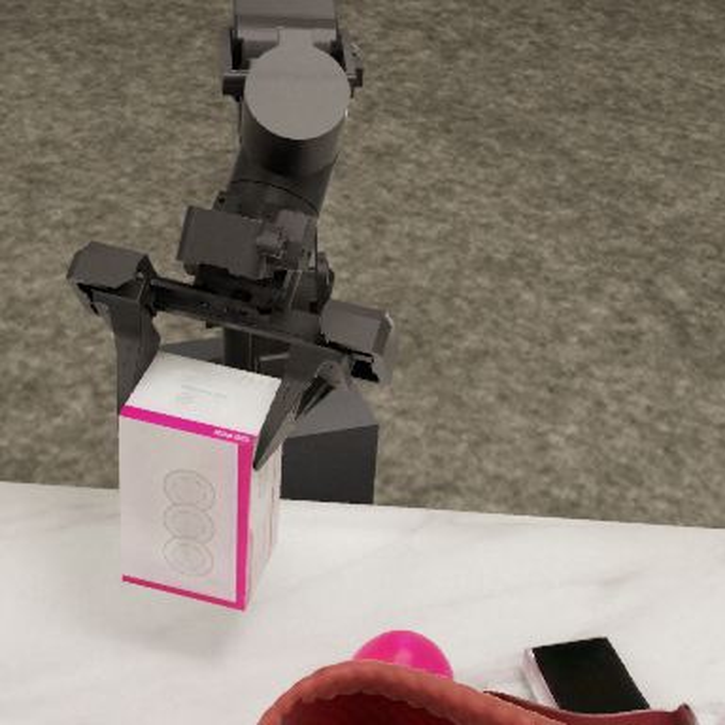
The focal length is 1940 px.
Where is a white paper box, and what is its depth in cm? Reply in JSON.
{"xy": [221, 550], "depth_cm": 111.3}
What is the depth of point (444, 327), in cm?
287.8
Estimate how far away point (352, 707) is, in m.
0.961
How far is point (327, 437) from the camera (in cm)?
139.9
